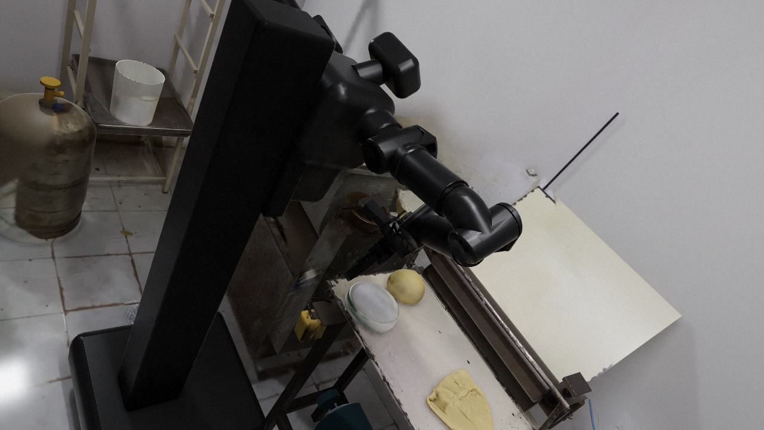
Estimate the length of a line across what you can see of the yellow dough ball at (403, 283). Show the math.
Actual size ~ 12.4 cm
Edge pixels: (392, 272), (420, 300)
Apparent size = sqrt((420 - 392)**2 + (300 - 272)**2) = 40 px
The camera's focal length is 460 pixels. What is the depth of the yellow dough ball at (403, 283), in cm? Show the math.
Distance = focal length * actual size / apparent size = 460 * 12.4 / 40 = 142.6 cm
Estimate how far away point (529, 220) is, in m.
1.623
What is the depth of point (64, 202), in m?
2.034
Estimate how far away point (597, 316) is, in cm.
141.8
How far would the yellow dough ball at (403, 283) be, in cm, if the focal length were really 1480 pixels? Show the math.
Distance = focal length * actual size / apparent size = 1480 * 12.4 / 40 = 458.8 cm
